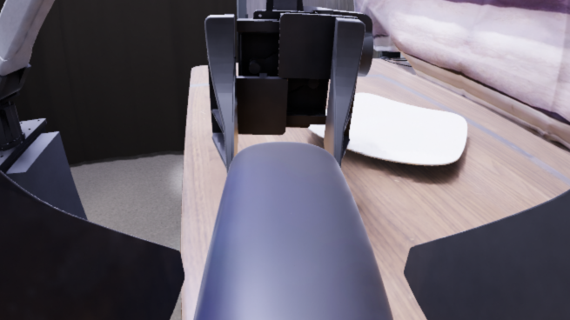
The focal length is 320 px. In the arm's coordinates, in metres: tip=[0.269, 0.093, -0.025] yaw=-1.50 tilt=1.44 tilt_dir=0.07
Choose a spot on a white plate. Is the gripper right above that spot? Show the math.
White plate: pixel (439, 134)
Going straight down, the gripper lands at: (296, 275)
Error right in the picture ~ 0.228 m
Error up in the picture ~ 0.310 m
Picture right, in the arm's axes = (cos(yaw), sin(yaw)) = (cos(-1.50), sin(-1.50)) = (0.071, -0.997)
Picture up, in the arm's axes = (-sin(yaw), cos(yaw)) = (0.997, 0.071)
Move = error right * picture right + error up * picture up = 0.228 * (0.071, -0.997) + 0.310 * (0.997, 0.071) = (0.325, -0.205) m
Target = tip + move = (0.269, 0.093) + (0.325, -0.205) = (0.594, -0.112) m
Distance to move = sqrt(0.325**2 + (-0.205)**2) = 0.384 m
Lined up (within 0.02 m)? 0.384 >= 0.02, so no
